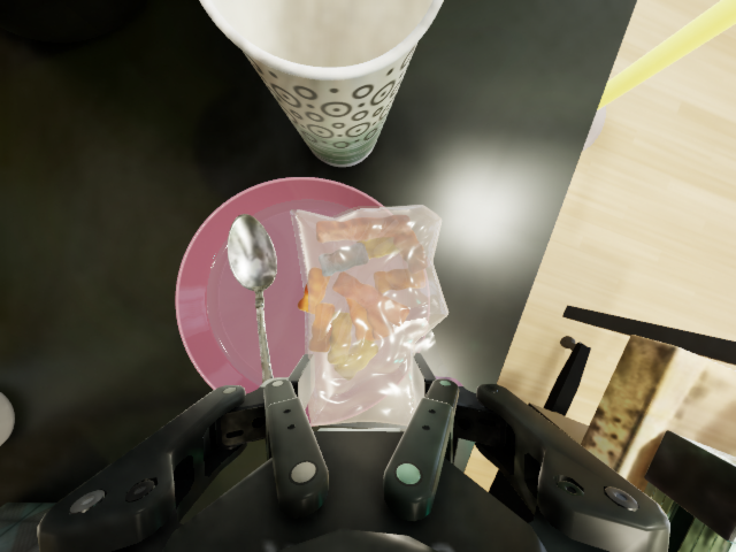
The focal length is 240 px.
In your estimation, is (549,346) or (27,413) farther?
(549,346)

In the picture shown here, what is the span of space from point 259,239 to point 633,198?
1.422 m

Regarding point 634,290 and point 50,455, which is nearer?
point 50,455

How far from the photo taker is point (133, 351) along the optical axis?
0.196m

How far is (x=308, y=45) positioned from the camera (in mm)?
148

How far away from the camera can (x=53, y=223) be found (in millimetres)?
186

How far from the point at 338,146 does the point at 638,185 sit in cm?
140.5

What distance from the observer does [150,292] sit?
193 millimetres

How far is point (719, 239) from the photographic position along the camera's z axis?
39.06 inches

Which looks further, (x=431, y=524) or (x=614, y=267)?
(x=614, y=267)

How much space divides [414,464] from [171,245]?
22.6cm

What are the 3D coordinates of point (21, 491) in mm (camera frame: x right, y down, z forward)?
(-290, 180, 199)

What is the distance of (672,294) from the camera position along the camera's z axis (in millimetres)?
999

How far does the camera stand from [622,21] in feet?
0.643

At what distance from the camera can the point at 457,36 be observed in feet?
0.625

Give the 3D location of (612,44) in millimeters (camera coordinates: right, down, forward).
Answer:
(202, -192, 197)

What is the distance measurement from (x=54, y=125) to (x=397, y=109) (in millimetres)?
263

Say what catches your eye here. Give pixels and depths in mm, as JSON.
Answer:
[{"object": "silver spoon", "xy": [246, 237], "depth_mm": 184}, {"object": "clear plastic package", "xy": [354, 280], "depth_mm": 134}]
